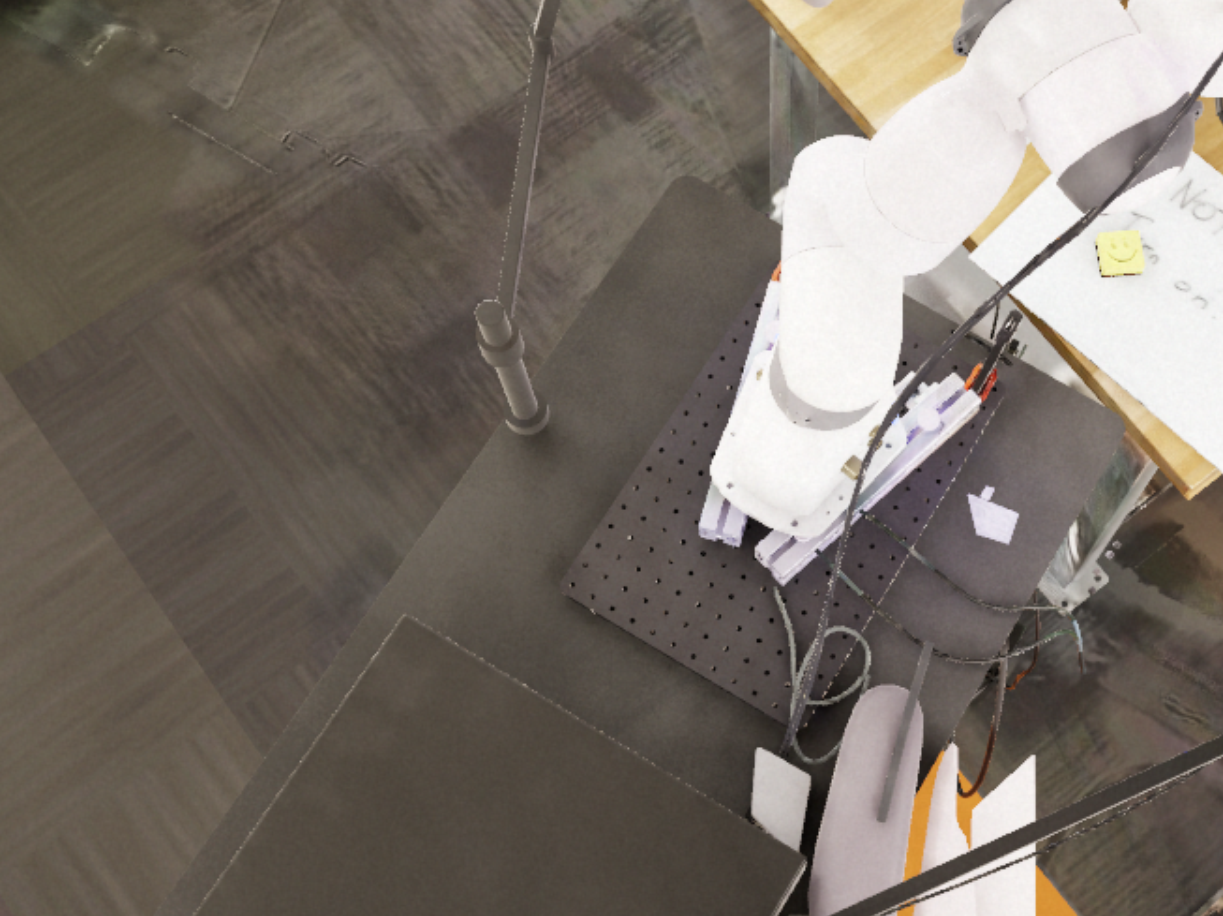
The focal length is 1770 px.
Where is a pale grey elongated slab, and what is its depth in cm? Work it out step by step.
Pixel: (868, 778)
Opposite edges: (833, 774), (915, 788)
Span in the image = √((915 − 833)² + (788 − 774)²) = 83 px
True span ≈ 8.5 cm
Depth = focal length × true span / span in the image = 1770 × 8.5 / 83 = 181.3 cm
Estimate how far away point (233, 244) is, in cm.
288.1
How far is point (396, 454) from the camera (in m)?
2.785
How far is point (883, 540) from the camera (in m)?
1.929
